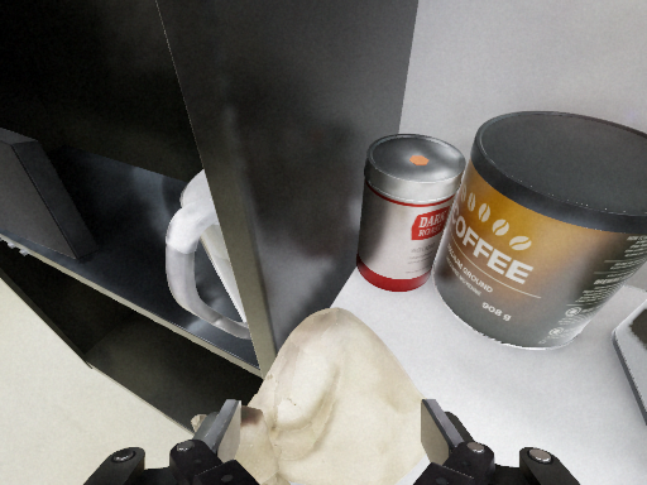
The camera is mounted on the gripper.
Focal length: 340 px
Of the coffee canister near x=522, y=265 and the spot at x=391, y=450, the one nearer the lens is the spot at x=391, y=450.
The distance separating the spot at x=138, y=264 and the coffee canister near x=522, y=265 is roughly 55.5 cm.
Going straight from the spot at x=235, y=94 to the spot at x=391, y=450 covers 23.5 cm.
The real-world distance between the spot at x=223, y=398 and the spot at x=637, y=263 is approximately 108.6 cm.
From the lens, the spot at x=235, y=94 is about 16.2 cm away.
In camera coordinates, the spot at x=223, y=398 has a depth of 106.6 cm.
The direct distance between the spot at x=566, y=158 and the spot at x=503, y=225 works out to 7.2 cm.
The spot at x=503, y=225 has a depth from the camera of 26.5 cm.
